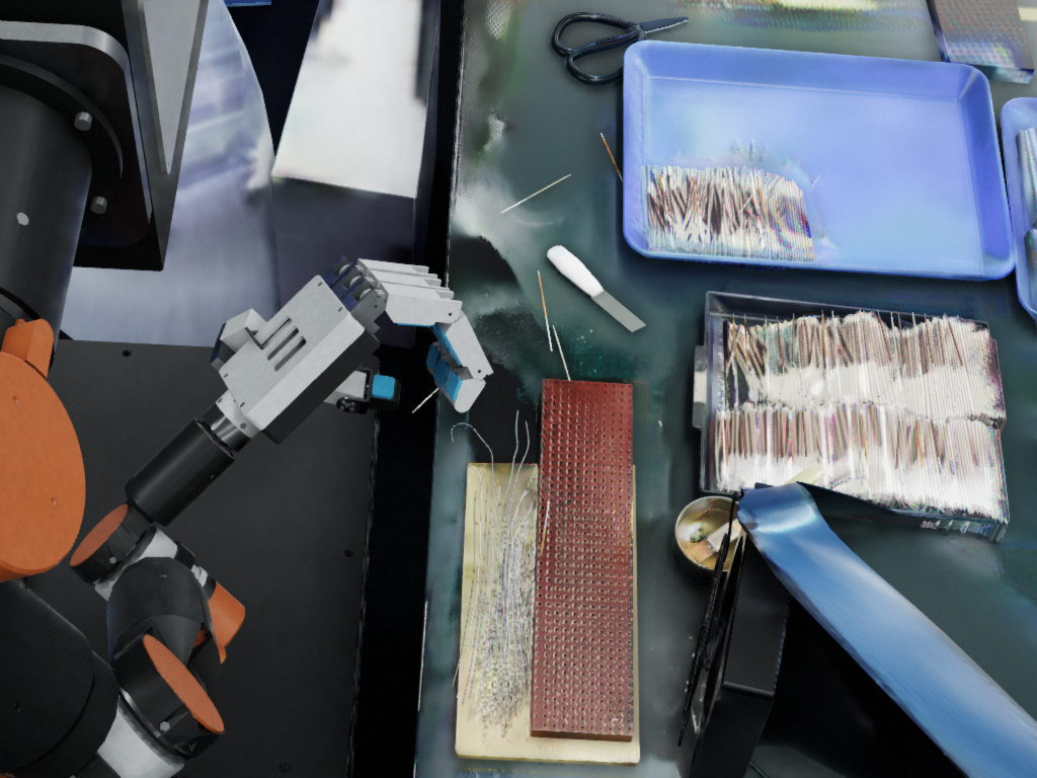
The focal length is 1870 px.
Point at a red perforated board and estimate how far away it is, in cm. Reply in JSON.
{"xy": [572, 679], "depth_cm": 142.0}
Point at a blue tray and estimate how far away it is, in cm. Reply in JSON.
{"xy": [879, 163], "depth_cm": 177.2}
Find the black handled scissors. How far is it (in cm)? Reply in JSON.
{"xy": [635, 33], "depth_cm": 184.7}
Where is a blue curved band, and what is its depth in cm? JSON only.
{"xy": [913, 670], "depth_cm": 124.6}
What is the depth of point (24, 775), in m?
1.18
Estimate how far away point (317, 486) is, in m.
2.00
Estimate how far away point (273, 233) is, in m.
2.49
